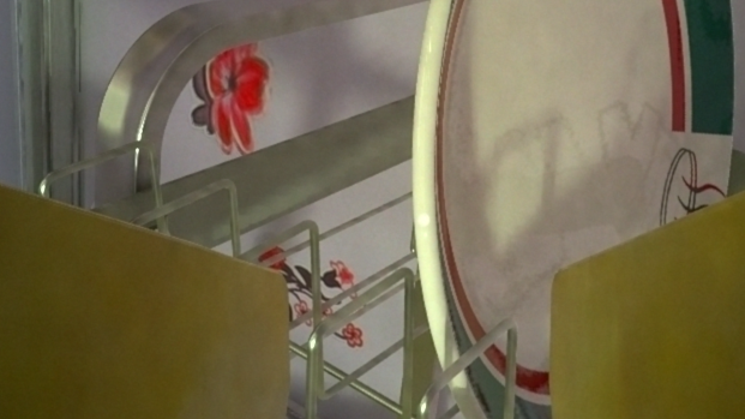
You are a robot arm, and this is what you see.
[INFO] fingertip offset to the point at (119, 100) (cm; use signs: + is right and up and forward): [-9.6, 0.2, 18.1]
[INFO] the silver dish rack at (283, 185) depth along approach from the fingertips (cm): 22.8
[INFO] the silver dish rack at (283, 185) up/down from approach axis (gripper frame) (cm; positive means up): -3.4
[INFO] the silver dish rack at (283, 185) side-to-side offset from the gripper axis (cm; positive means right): -5.6
